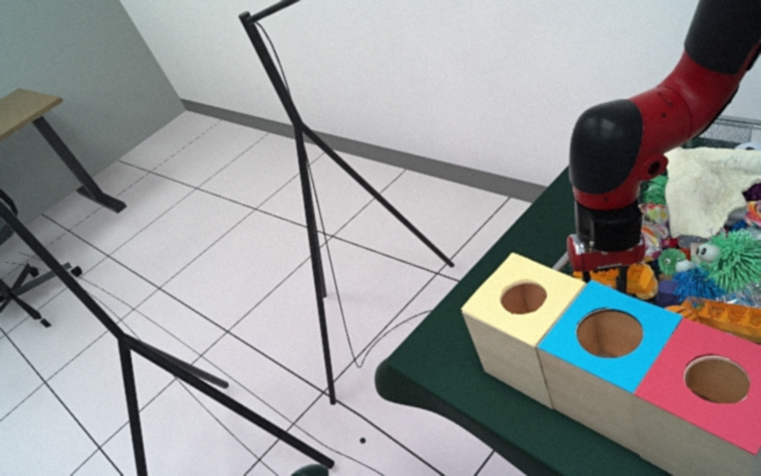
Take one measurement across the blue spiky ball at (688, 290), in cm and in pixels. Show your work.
Real span: about 5.8 cm
Opposite edges: (679, 300), (707, 272)
Apparent span = sqrt((707 - 679)^2 + (300 - 272)^2) = 40 px
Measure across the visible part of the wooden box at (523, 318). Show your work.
Real span: about 19.5 cm
Opposite edges: (498, 379), (545, 266)
Apparent span = sqrt((545 - 498)^2 + (379 - 266)^2) = 122 px
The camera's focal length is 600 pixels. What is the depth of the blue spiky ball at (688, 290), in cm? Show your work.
Distance from the camera = focal length * real span / apparent span = 600 * 5.8 / 40 = 87.0 cm
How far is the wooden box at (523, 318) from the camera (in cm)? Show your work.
Distance from the camera = focal length * real span / apparent span = 600 * 19.5 / 122 = 95.9 cm
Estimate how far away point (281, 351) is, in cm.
224.1
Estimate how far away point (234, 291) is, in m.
2.626
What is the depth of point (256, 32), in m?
1.426
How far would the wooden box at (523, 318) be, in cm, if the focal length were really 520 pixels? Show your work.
Distance from the camera = focal length * real span / apparent span = 520 * 19.5 / 122 = 83.1 cm
